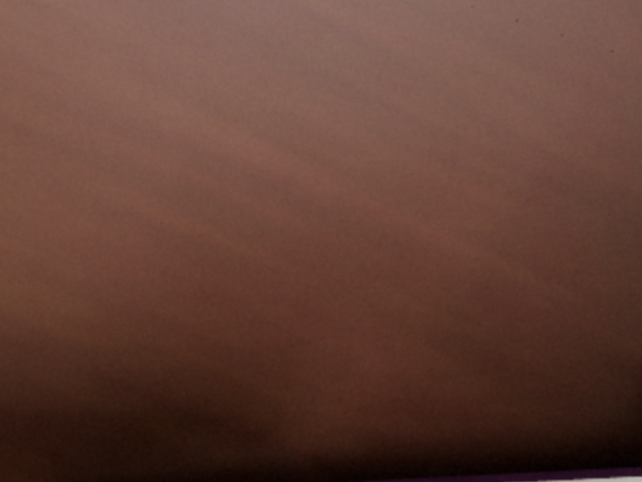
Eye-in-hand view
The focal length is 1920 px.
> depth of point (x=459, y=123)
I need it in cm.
15.2 centimetres
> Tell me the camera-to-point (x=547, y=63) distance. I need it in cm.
15.0 centimetres
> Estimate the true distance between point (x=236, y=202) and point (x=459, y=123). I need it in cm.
1.9 centimetres
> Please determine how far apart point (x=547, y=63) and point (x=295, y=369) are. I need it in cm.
3.4 centimetres
